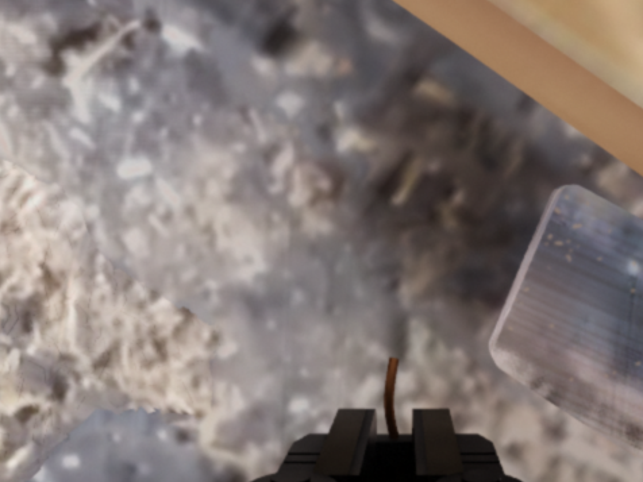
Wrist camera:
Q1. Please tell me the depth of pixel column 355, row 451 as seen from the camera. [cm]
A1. Estimated at 11.1 centimetres.

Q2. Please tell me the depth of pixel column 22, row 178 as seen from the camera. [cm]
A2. Estimated at 24.5 centimetres.

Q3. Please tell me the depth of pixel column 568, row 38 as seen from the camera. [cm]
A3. Estimated at 15.2 centimetres.

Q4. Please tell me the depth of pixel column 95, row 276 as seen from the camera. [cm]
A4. Estimated at 24.4 centimetres.

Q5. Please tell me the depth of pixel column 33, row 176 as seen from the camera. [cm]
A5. Estimated at 24.5 centimetres.

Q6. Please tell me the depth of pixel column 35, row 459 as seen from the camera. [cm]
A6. Estimated at 25.0 centimetres.

